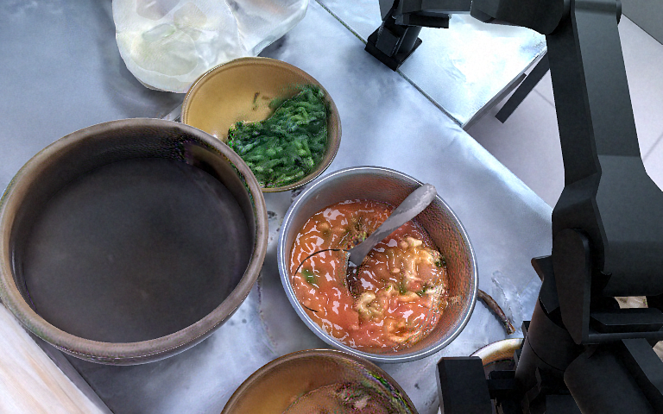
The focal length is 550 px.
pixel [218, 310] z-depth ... 47 cm.
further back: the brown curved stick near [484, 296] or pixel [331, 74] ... Pixel [331, 74].
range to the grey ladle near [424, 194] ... 65 cm.
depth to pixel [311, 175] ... 64 cm.
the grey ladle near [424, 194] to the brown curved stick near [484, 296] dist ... 15 cm.
